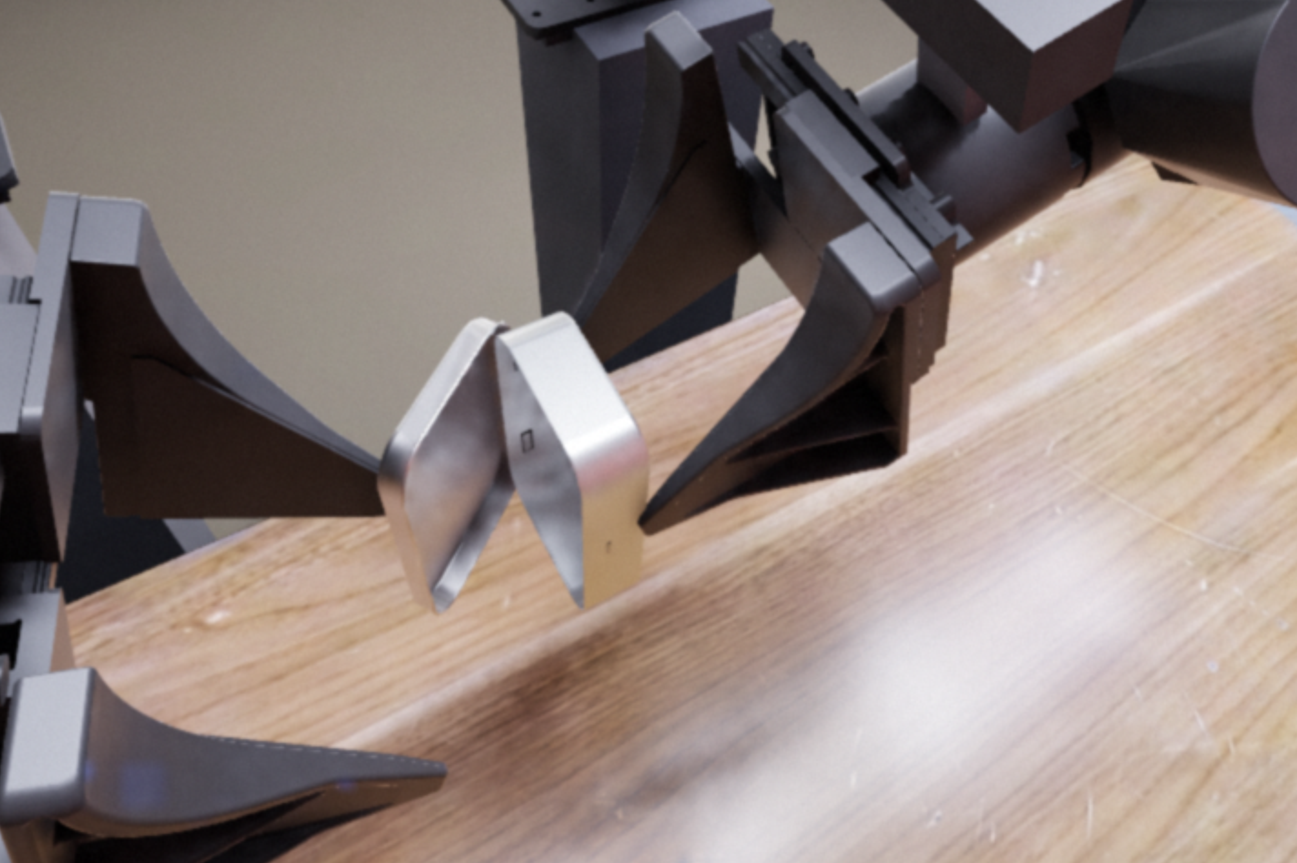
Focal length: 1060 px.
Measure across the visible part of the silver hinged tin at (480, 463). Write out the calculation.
Real size ≈ 6.7 cm
Endpoints: (379, 467), (648, 457)
Apparent size = sqrt((648 - 379)^2 + (467 - 457)^2) = 269 px
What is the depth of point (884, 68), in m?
2.130
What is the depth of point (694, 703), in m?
0.443
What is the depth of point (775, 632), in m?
0.467
